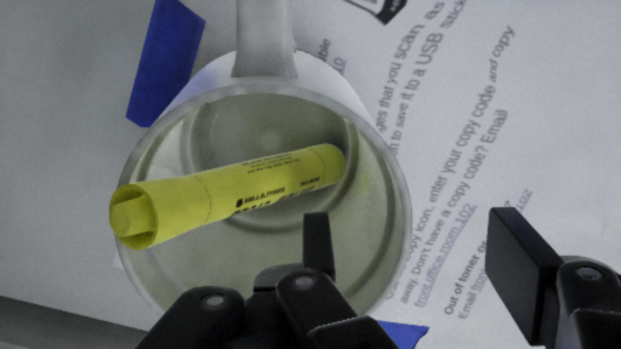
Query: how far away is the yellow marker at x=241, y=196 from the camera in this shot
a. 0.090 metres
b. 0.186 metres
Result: b
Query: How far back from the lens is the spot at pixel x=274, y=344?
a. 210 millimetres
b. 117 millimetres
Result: b
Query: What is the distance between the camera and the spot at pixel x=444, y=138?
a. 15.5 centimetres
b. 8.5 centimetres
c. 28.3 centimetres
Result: c
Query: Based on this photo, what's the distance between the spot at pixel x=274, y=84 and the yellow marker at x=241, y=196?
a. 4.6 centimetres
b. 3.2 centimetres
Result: a
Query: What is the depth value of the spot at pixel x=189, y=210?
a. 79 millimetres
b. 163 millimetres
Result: b
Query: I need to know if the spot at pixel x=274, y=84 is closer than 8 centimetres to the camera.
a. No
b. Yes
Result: a
